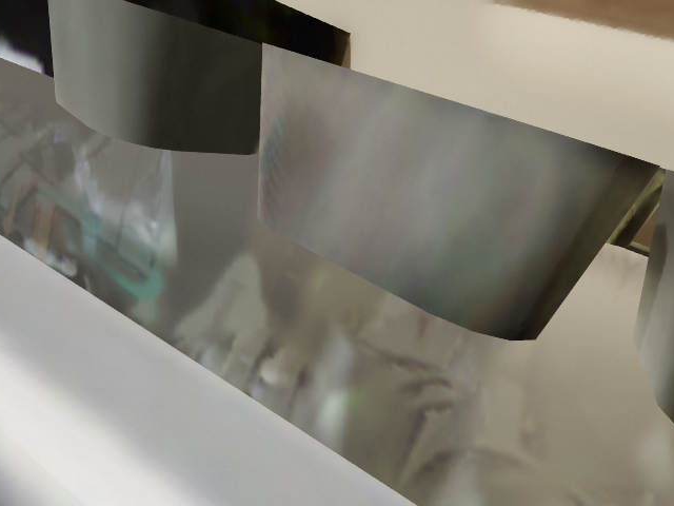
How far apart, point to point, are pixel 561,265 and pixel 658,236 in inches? 1.4
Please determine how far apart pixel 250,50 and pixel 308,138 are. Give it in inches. 3.1
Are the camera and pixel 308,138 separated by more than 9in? no
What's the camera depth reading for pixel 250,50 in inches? 7.3
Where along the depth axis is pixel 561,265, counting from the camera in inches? 4.1
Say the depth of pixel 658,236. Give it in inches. 4.9
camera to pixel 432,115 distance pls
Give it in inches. 4.0
